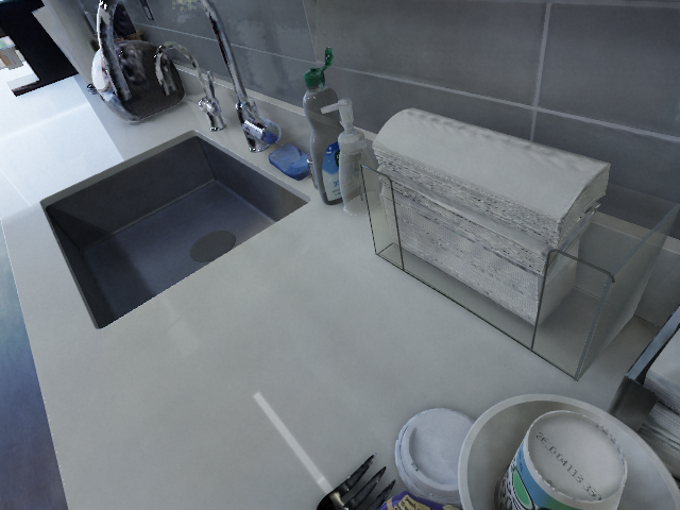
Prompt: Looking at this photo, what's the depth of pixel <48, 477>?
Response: Approximately 140.3cm

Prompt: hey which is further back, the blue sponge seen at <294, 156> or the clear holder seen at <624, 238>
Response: The blue sponge

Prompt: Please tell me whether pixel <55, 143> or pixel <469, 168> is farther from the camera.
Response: Pixel <55, 143>

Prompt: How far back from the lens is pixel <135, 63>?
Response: Approximately 117.6cm

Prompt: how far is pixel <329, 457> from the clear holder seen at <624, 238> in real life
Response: Approximately 37.4cm

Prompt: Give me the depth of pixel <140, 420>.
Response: Approximately 49.2cm

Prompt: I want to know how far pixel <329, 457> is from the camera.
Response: Approximately 41.8cm

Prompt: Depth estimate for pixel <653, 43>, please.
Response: Approximately 33.8cm

